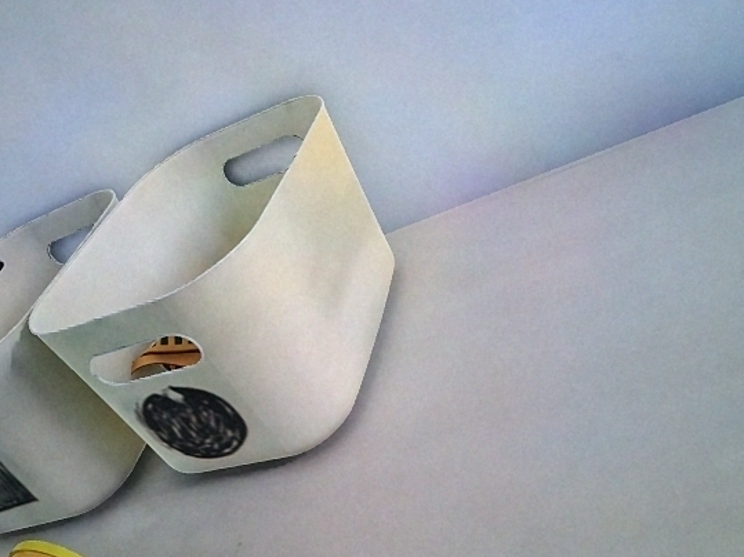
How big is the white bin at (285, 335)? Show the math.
Physical size ≈ 22.5 cm
Edges: (125, 420), (358, 180)
Size in the image = √((358 − 125)² + (420 − 180)²) = 334 px
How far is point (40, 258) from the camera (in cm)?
73.6
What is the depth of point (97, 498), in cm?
55.8
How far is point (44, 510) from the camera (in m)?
0.563
